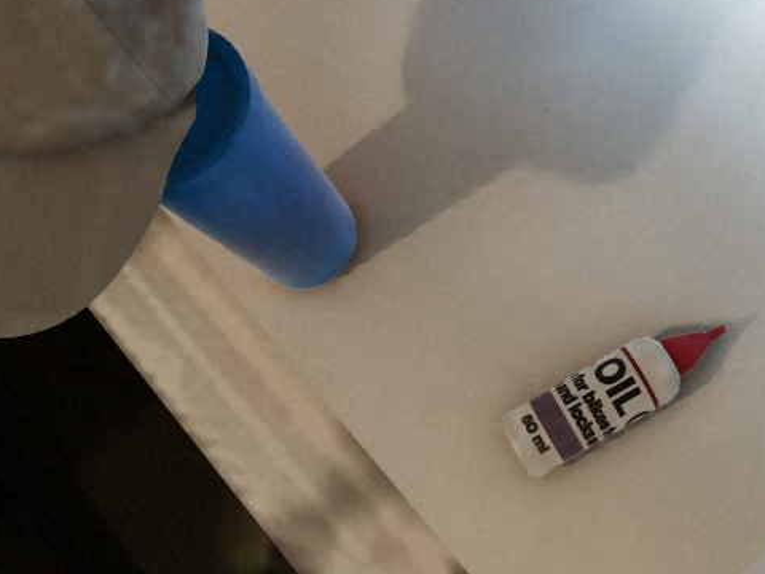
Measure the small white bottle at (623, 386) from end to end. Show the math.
True size ≈ 14.2 cm
Edges: (515, 450), (725, 327)
Apparent size = √((725 - 515)² + (450 - 327)²) = 243 px
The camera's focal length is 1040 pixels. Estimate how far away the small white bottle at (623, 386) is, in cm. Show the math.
Distance from the camera = focal length · true size / apparent size = 1040 · 14.2 / 243 = 60.8 cm
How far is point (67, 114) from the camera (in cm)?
39.5
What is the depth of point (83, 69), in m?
0.39
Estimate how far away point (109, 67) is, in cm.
38.6
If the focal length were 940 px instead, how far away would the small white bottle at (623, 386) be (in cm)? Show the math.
Distance from the camera = focal length · true size / apparent size = 940 · 14.2 / 243 = 54.9 cm
